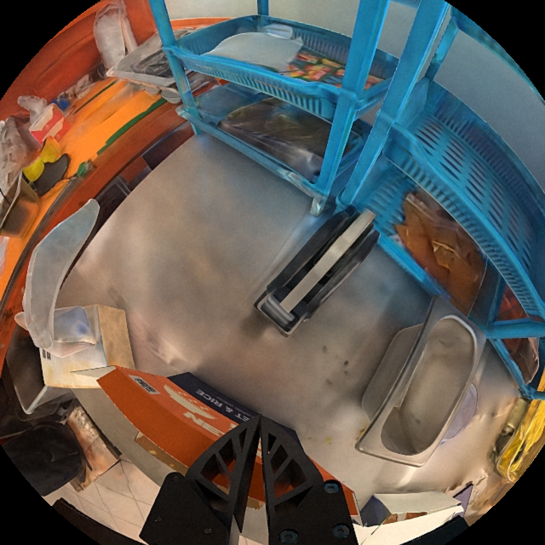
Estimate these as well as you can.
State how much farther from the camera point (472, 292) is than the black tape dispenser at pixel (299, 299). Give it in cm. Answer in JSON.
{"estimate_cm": 4.8}
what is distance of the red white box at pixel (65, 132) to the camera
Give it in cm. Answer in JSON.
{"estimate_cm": 40.3}
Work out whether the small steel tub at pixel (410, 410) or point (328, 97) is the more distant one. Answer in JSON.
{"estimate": "small steel tub at pixel (410, 410)"}
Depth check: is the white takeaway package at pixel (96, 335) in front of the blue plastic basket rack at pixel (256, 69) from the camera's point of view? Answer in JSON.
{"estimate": false}
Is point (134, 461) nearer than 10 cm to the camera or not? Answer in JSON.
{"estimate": false}
